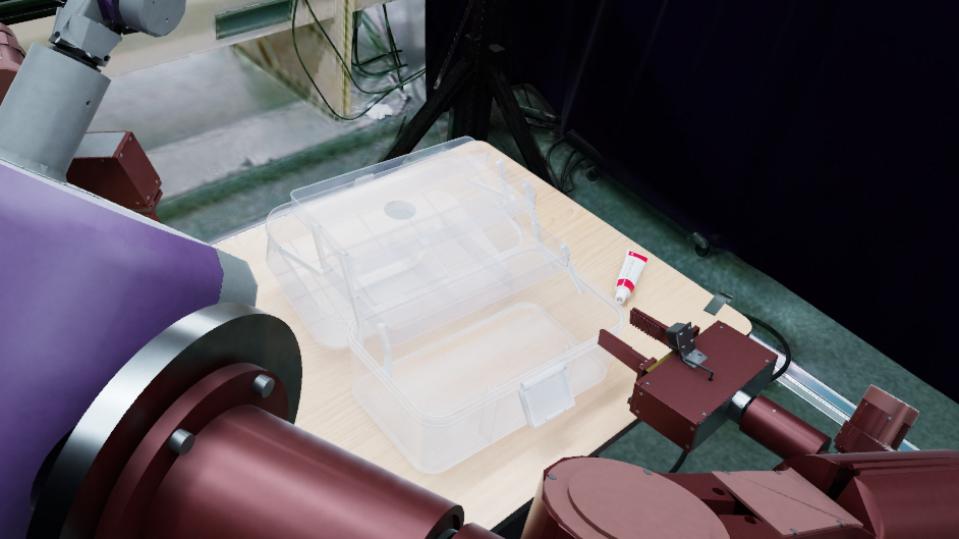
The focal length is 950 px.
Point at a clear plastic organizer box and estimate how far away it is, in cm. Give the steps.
Location: (446, 251)
Endpoints: (364, 168), (538, 426)
Apparent span = √((538 − 364)² + (426 − 168)²) = 311 px
Real span ≈ 40.0 cm
Depth = focal length × real span ÷ apparent span = 950 × 40.0 ÷ 311 = 122.2 cm
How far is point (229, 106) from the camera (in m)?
2.73
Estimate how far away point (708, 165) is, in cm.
238.8
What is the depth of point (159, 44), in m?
2.19
